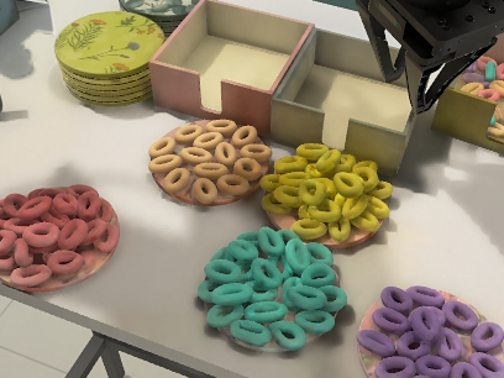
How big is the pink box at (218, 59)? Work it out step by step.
Actual size ≈ 11.8 cm
Edge pixels: (161, 44), (284, 78)
Size in the image = √((284 − 161)² + (78 − 44)²) = 128 px
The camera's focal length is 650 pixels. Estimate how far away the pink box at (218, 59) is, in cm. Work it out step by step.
Distance = focal length × actual size ÷ size in the image = 650 × 11.8 ÷ 128 = 59.9 cm
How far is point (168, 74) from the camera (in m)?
0.577
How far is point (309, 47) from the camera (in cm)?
60.9
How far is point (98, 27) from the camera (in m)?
0.622
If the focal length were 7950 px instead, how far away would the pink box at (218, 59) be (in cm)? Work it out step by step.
Distance = focal length × actual size ÷ size in the image = 7950 × 11.8 ÷ 128 = 732.9 cm
